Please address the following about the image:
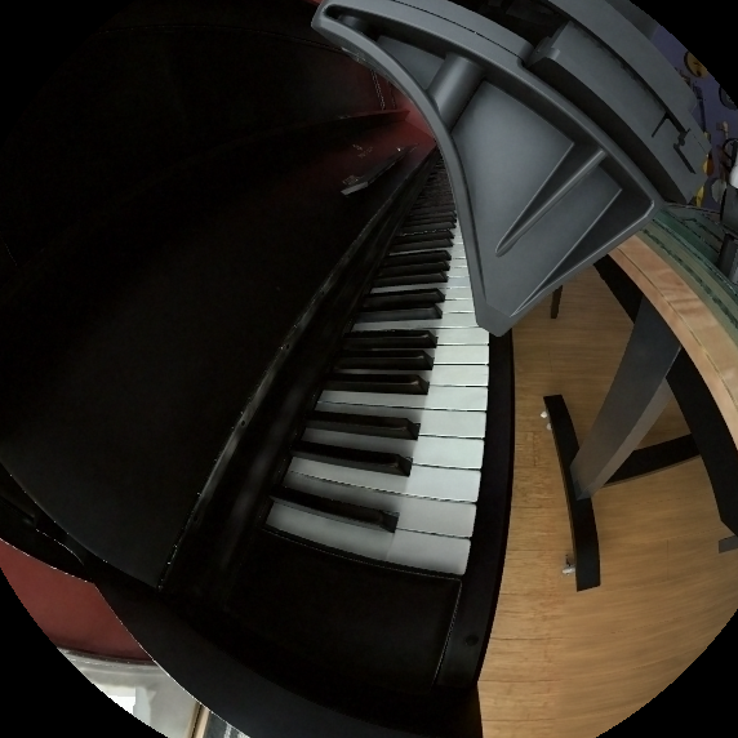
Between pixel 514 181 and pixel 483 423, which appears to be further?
pixel 483 423

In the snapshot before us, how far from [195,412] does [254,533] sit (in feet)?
0.310

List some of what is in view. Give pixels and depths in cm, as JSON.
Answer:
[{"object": "white piano key", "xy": [450, 560], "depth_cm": 14.7}]

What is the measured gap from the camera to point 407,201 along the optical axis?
526mm

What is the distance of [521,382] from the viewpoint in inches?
42.08

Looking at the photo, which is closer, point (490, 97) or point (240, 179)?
point (490, 97)

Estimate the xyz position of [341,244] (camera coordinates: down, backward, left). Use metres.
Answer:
(-0.143, -0.324, 0.033)

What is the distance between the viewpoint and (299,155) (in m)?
0.372

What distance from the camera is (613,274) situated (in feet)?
1.210

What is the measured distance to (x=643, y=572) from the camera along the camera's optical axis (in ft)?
1.533

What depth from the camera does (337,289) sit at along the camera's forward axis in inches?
12.61

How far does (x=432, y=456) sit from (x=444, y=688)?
0.528 feet

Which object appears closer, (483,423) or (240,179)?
(483,423)

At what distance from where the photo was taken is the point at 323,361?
27.3cm

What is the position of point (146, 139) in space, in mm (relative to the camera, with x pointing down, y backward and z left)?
(-246, -195, 249)

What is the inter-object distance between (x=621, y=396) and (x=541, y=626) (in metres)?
0.668

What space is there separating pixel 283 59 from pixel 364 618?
0.776 m

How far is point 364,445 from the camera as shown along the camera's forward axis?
22.3 cm
